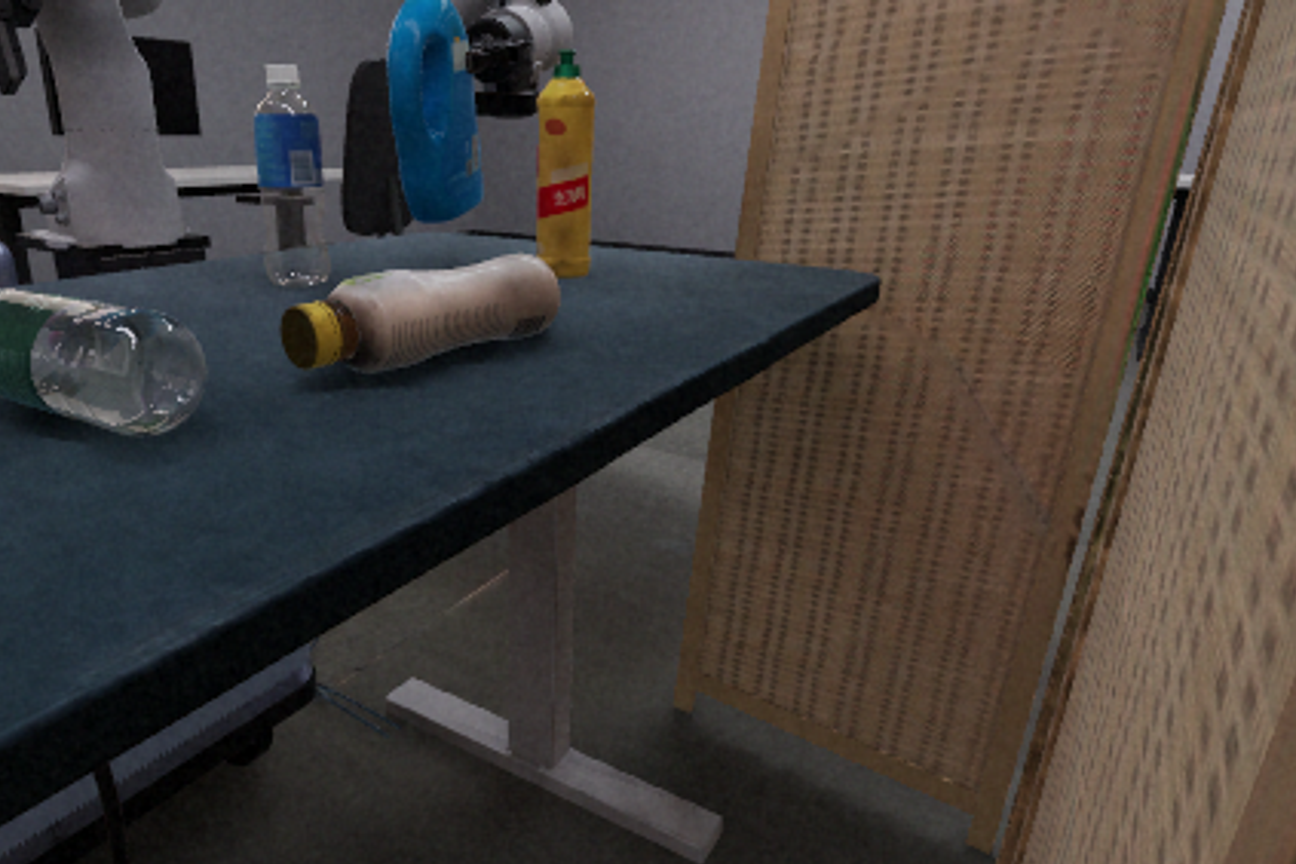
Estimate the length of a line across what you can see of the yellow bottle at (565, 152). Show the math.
Real size ≈ 20.3 cm
Edge pixels: (565, 79), (565, 278)
Size in the image = 278 - 79 = 199 px
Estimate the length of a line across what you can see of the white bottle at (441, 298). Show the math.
Real size ≈ 5.5 cm
Edge pixels: (436, 270), (451, 348)
Size in the image = √((451 - 436)² + (348 - 270)²) = 79 px
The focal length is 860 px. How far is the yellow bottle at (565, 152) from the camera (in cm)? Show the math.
Depth = focal length × real size / size in the image = 860 × 20.3 / 199 = 87.7 cm
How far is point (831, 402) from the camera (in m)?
1.138
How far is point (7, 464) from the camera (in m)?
0.417
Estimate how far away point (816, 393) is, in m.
1.149
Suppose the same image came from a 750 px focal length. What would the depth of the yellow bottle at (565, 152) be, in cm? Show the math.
Depth = focal length × real size / size in the image = 750 × 20.3 / 199 = 76.5 cm
